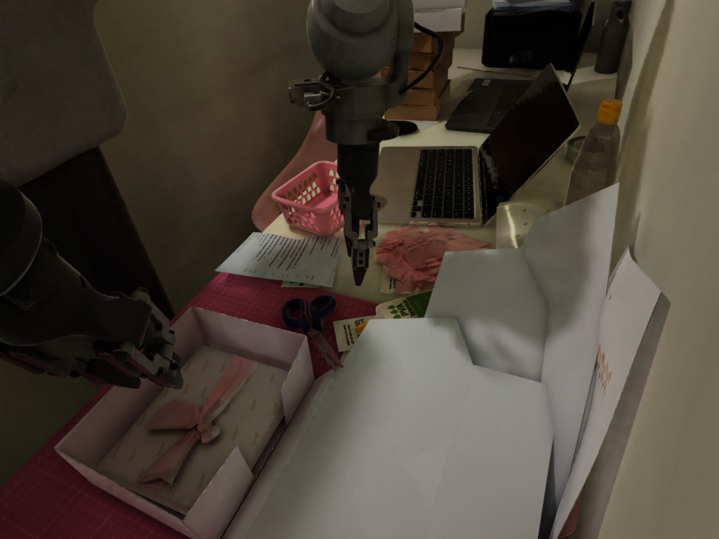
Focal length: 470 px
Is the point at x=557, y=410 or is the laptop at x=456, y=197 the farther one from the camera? The laptop at x=456, y=197.
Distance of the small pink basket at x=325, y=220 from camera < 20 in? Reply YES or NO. NO.
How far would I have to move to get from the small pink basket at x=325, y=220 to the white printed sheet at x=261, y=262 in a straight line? 5.2 in.
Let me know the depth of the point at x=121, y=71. 41.8 in.
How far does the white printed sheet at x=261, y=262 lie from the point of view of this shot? 30.0 in.
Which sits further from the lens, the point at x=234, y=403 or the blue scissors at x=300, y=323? The blue scissors at x=300, y=323.
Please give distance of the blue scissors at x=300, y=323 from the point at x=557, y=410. 13.0 in.
